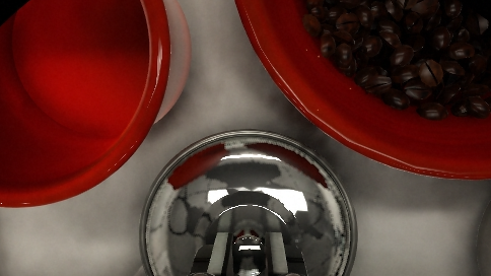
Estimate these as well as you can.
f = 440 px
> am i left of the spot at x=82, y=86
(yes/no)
No
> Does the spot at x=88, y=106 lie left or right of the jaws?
Left
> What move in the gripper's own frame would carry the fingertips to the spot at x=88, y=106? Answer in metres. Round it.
0.07 m to the left, 0.06 m up, 0.03 m forward
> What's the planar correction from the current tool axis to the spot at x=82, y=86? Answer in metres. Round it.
0.07 m to the left, 0.07 m up
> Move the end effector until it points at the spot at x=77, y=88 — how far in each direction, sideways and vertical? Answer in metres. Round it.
0.08 m to the left, 0.07 m up
